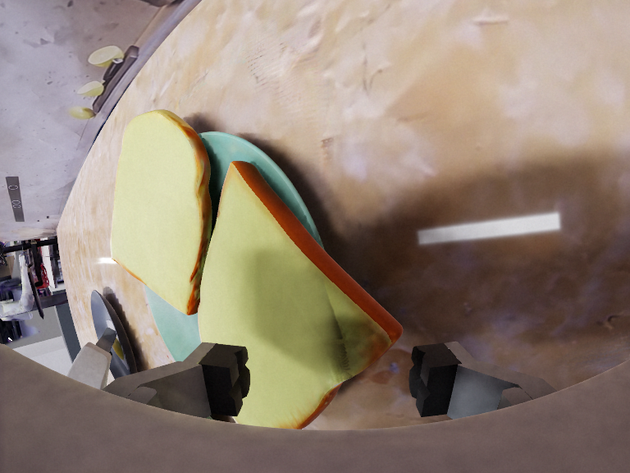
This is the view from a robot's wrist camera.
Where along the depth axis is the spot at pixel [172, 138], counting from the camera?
~0.136 m.
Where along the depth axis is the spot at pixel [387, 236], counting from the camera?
~0.115 m.
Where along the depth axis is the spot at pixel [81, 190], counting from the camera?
~0.406 m.
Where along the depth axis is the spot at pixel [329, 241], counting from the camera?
~0.131 m.
